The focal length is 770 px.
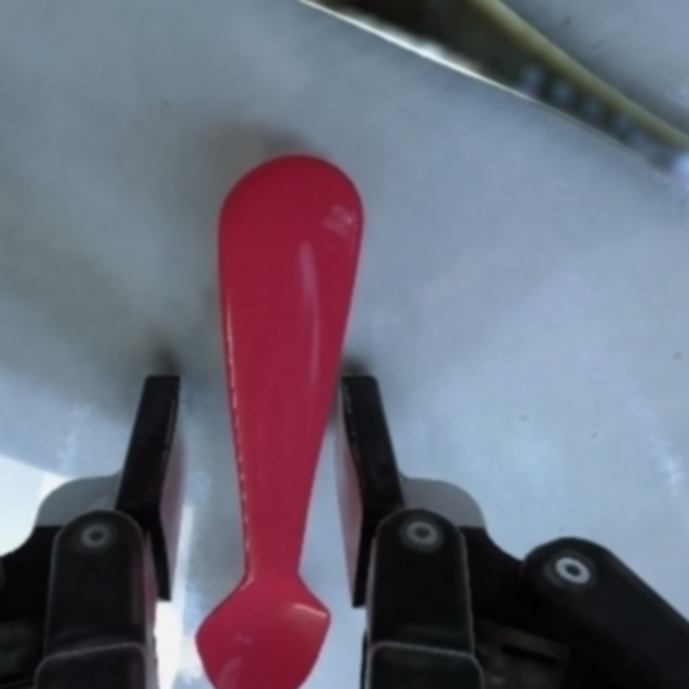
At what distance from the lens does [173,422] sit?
0.13m

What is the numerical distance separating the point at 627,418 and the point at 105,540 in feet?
0.35

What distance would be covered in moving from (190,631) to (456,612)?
0.444 ft

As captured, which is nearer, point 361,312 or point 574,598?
point 574,598

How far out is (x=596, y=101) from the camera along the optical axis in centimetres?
10.4

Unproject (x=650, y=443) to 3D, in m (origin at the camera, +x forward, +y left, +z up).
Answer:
(0.166, -0.062, -0.020)

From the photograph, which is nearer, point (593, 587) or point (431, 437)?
point (593, 587)

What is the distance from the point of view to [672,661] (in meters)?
0.09

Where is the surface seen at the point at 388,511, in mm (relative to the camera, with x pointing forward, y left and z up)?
(114, -6, -24)

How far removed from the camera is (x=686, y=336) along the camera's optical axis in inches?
5.77

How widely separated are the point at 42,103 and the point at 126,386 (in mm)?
57

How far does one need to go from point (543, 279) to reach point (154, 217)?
6.6 centimetres

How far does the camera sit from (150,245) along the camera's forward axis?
0.12 m

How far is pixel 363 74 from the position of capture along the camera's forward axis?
10.9 centimetres

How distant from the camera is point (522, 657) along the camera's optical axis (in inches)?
4.10

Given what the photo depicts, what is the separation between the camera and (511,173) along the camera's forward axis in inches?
4.77
